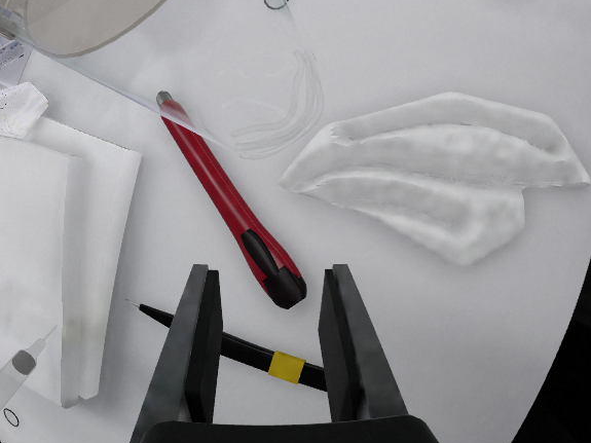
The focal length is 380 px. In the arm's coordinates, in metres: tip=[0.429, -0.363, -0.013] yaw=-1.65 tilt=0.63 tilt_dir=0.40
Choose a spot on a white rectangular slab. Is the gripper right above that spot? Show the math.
White rectangular slab: at (53, 235)
Spot straight below the gripper: (313, 275)
Offset right in the image ≈ -0.131 m
Offset up in the image ≈ 0.014 m
Image right, in the arm's axes = (cos(yaw), sin(yaw)) = (cos(-1.65), sin(-1.65)) = (-0.079, -0.997)
Image up, in the arm's axes = (-sin(yaw), cos(yaw)) = (0.997, -0.079)
Move = offset right × image right + offset up × image up = -0.131 × (-0.079, -0.997) + 0.014 × (0.997, -0.079) = (0.024, 0.130) m
New position = tip + move = (0.429, -0.363) + (0.024, 0.130) = (0.453, -0.233) m
Length of the move = √(0.024² + 0.130²) = 0.132 m
Lined up (within 0.02 m)? 0.132 ≥ 0.02, so no
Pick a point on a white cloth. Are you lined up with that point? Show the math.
White cloth: at (411, 176)
Spot straight below the gripper: (313, 275)
Offset right in the image ≈ 0.044 m
Offset up in the image ≈ 0.042 m
Image right, in the arm's axes = (cos(yaw), sin(yaw)) = (cos(-1.65), sin(-1.65)) = (-0.079, -0.997)
Image up, in the arm's axes = (-sin(yaw), cos(yaw)) = (0.997, -0.079)
Move = offset right × image right + offset up × image up = 0.044 × (-0.079, -0.997) + 0.042 × (0.997, -0.079) = (0.038, -0.047) m
New position = tip + move = (0.429, -0.363) + (0.038, -0.047) = (0.467, -0.410) m
Length of the move = √(0.038² + (-0.047)²) = 0.060 m
Lined up (within 0.02 m)? 0.060 ≥ 0.02, so no
